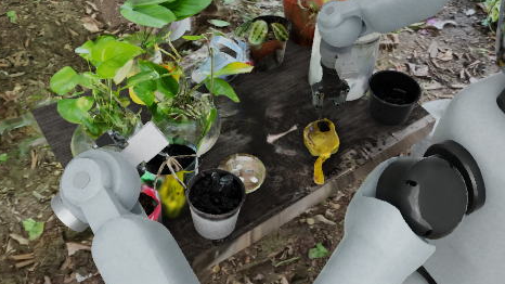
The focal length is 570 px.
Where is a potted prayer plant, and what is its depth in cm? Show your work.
Pixel: (271, 33)
Endpoints: (256, 17), (277, 67)
Size in the image = √((277 − 256)² + (67 − 17)²) = 54 px
Actual size ≈ 16.1 cm
Distance = focal length × actual size ÷ size in the image = 570 × 16.1 ÷ 54 = 169.9 cm
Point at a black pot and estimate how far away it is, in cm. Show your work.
Pixel: (397, 113)
Endpoints: (394, 70), (394, 125)
Size in the image = 125 − 70 = 55 px
Actual size ≈ 15.4 cm
Distance = focal length × actual size ÷ size in the image = 570 × 15.4 ÷ 55 = 159.6 cm
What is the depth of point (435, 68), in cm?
289.6
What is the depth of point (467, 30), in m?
3.22
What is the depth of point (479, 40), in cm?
314.8
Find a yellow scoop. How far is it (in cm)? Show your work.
Pixel: (325, 141)
Endpoints: (312, 154), (339, 147)
Size in the image = √((339 − 312)² + (154 − 147)²) = 28 px
Actual size ≈ 6.8 cm
Distance = focal length × actual size ÷ size in the image = 570 × 6.8 ÷ 28 = 138.4 cm
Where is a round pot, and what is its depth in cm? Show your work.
Pixel: (206, 189)
Endpoints: (200, 235), (224, 170)
Size in the image = √((224 − 200)² + (235 − 170)²) = 69 px
Actual size ≈ 14.2 cm
Distance = focal length × actual size ÷ size in the image = 570 × 14.2 ÷ 69 = 117.3 cm
